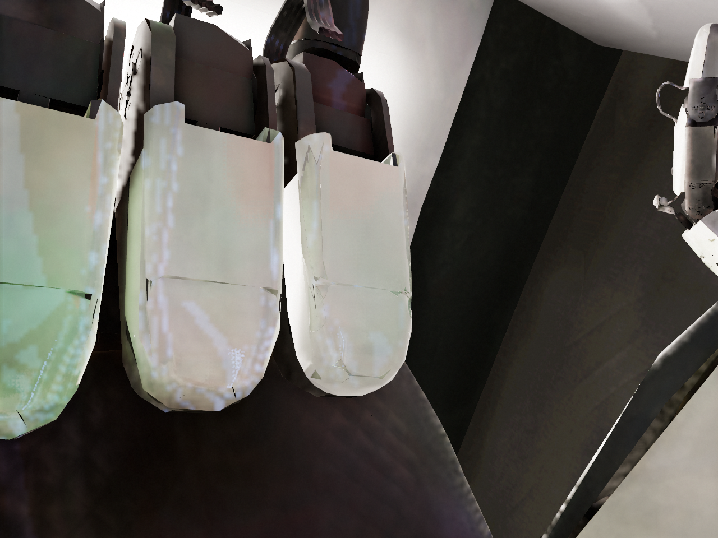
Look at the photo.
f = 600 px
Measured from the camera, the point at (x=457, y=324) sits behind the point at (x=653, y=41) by 61.5 cm.
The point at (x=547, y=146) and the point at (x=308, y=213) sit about 117.0 cm from each other.
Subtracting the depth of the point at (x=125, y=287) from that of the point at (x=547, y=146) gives 109.7 cm.
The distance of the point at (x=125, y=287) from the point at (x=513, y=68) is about 111.5 cm.
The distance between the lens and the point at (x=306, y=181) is 7.5 cm.
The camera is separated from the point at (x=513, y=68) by 107.5 cm.
